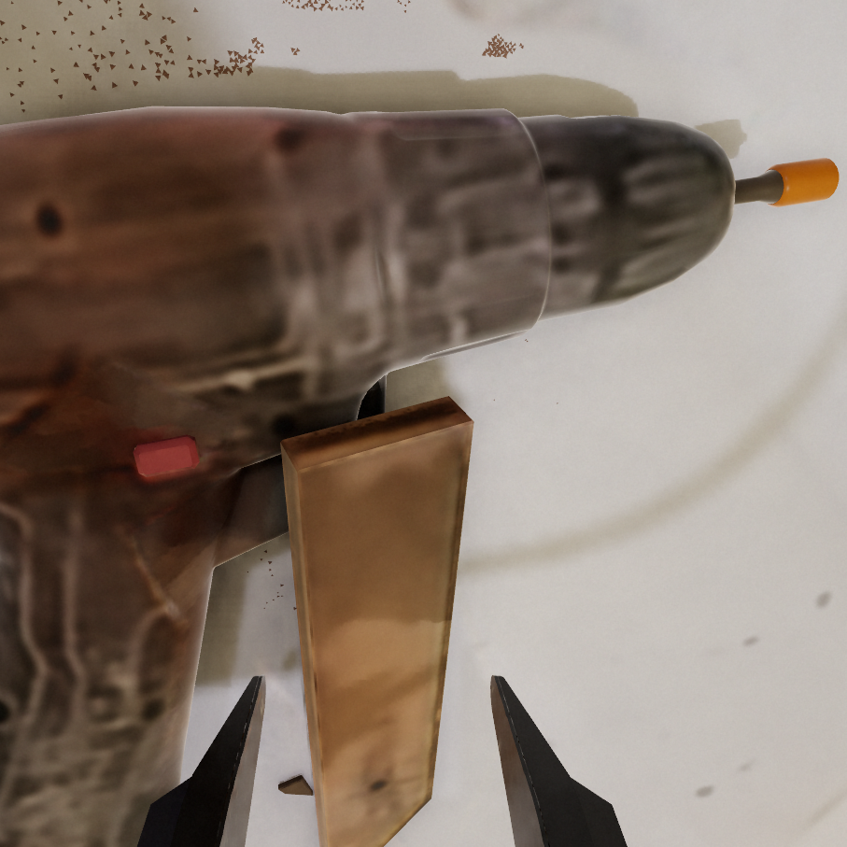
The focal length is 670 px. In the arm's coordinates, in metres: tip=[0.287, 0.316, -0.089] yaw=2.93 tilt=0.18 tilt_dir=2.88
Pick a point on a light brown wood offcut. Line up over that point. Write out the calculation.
Light brown wood offcut: pixel (382, 740)
Going straight down, the gripper lands at: (370, 654)
Gap right in the picture ≈ 0.005 m
Gap up in the picture ≈ -0.037 m
Picture right, in the arm's axes = (cos(yaw), sin(yaw)) = (cos(2.93), sin(2.93)) = (-0.978, 0.210)
Picture up, in the arm's axes = (-sin(yaw), cos(yaw)) = (-0.210, -0.978)
Move = gap right * picture right + gap up * picture up = 0.005 * (-0.978, 0.210) + (-0.037) * (-0.210, -0.978) = (0.003, 0.037) m
Target = tip + move = (0.287, 0.316) + (0.003, 0.037) = (0.290, 0.353) m
Distance to move = sqrt(0.003^2 + 0.037^2) = 0.037 m
Already lined up (within 0.02 m)? 0.037 >= 0.02, so no
